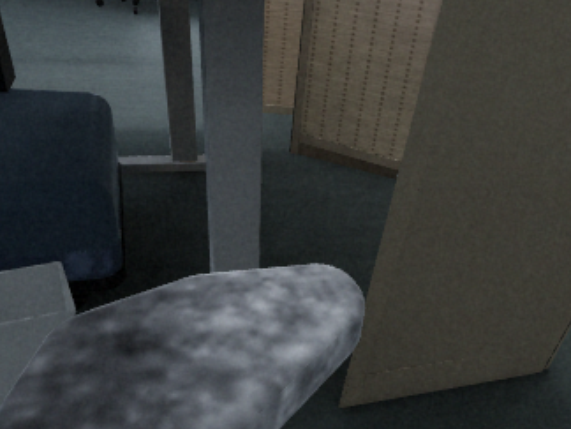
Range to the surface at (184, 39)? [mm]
Roughly 1621 mm from the viewpoint.
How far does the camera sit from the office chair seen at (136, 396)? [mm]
Estimated at 317 mm.
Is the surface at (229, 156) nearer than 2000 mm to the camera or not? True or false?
True.
